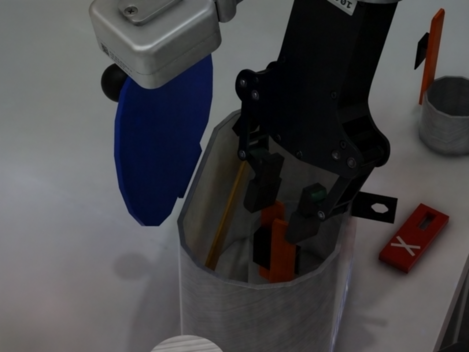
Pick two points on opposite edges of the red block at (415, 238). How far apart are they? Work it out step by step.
True span: about 2.3 cm
Edge pixels: (400, 227), (427, 248)
Apparent span = sqrt((427 - 400)^2 + (248 - 227)^2) = 34 px
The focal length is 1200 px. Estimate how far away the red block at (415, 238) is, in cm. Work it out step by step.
Depth = focal length * true span / apparent span = 1200 * 2.3 / 34 = 81.2 cm
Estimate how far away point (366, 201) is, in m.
0.66
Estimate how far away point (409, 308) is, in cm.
76.1
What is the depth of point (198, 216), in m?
0.69
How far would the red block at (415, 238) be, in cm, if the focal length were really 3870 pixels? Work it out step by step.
Depth = focal length * true span / apparent span = 3870 * 2.3 / 34 = 261.8 cm
